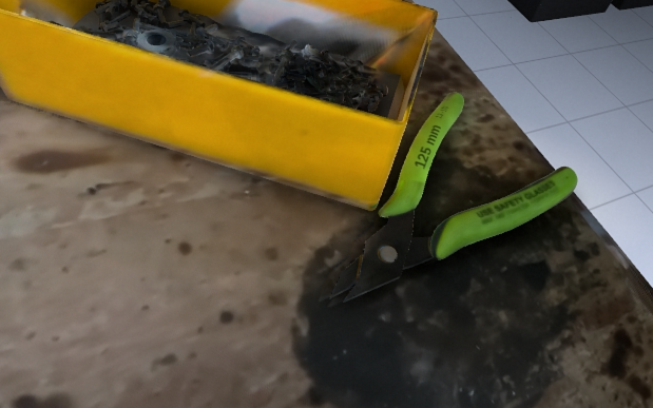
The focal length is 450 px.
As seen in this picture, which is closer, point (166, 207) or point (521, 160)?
point (166, 207)

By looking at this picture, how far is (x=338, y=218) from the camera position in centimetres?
20.2

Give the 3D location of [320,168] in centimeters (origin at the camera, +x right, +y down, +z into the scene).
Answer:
(-0.2, -1.5, 19.3)

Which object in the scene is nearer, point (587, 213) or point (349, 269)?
point (349, 269)

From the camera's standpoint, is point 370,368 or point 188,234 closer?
point 370,368

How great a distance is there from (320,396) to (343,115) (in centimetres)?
10.1

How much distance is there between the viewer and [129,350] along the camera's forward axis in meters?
0.165

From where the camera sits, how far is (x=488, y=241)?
20.2 cm

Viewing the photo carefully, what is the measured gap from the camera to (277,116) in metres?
0.177

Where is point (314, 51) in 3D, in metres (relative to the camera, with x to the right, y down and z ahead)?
(-0.006, -0.081, 0.237)

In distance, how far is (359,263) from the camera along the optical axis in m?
0.184

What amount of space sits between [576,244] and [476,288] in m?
0.060

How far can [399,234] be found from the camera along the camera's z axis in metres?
0.190

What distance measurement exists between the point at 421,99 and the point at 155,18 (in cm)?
14.8

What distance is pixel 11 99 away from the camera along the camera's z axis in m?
0.220

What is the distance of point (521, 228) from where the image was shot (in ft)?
0.683

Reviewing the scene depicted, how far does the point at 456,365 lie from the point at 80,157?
0.597ft
